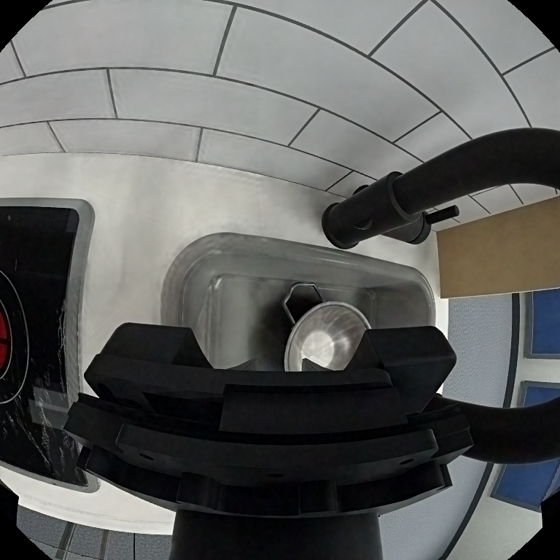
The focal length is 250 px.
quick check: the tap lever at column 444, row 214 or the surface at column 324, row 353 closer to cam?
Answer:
tap lever at column 444, row 214
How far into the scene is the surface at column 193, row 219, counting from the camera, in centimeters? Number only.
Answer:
14.3
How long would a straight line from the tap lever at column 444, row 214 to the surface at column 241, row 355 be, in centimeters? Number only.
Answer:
19.3
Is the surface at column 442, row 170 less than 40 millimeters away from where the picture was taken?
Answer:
No.
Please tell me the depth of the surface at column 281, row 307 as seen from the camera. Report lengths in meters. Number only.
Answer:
0.228
